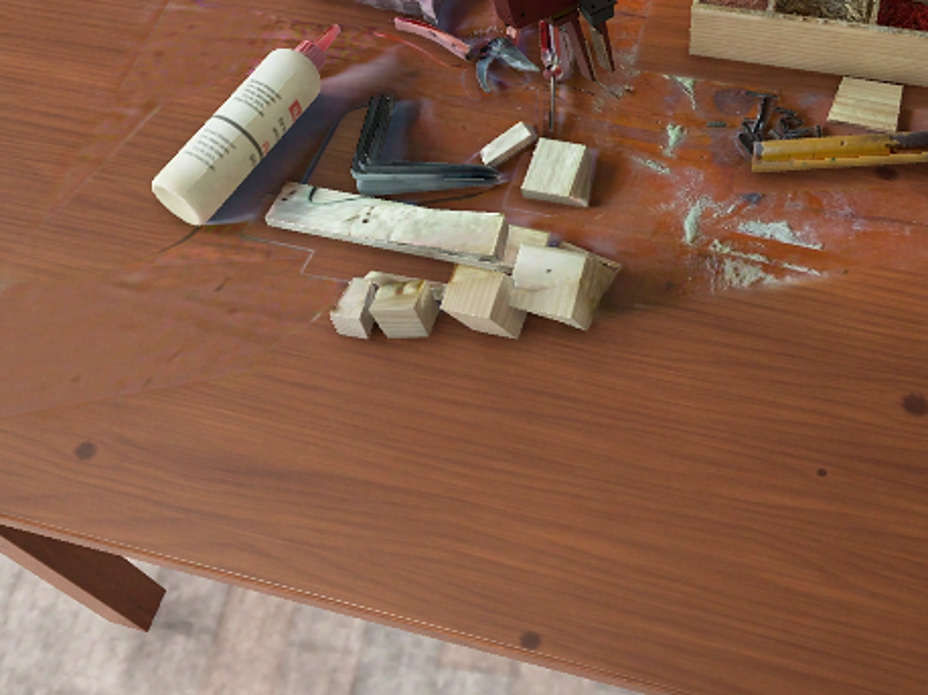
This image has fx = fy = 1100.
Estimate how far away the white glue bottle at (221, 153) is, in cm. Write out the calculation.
Real size ≈ 19.0 cm
Endpoints: (171, 210), (307, 56)
Size in the image = √((307 − 171)² + (210 − 56)²) = 205 px
Depth = focal length × real size ÷ size in the image = 1100 × 19.0 ÷ 205 = 102.0 cm
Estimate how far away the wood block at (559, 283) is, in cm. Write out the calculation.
Real size ≈ 7.9 cm
Endpoints: (515, 269), (603, 297)
Size in the image = √((603 − 515)² + (297 − 269)²) = 92 px
Depth = focal length × real size ÷ size in the image = 1100 × 7.9 ÷ 92 = 94.5 cm
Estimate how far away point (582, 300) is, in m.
0.91
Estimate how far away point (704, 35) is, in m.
1.04
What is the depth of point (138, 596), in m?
1.56
